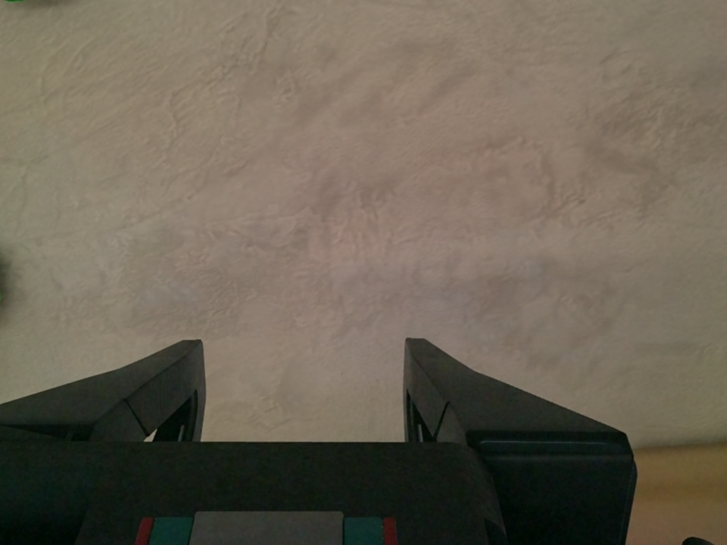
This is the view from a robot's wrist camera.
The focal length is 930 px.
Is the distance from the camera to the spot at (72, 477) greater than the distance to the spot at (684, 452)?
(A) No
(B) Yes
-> (A)
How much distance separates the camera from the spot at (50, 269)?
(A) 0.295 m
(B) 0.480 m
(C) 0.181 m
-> (A)
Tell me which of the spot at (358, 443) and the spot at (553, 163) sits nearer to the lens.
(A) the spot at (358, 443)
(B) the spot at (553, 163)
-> (A)
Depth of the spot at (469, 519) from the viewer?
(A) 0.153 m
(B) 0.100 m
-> (B)
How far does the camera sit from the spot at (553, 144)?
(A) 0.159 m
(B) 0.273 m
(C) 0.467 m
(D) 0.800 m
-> (B)
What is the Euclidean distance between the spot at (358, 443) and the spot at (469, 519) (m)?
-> 0.018 m.
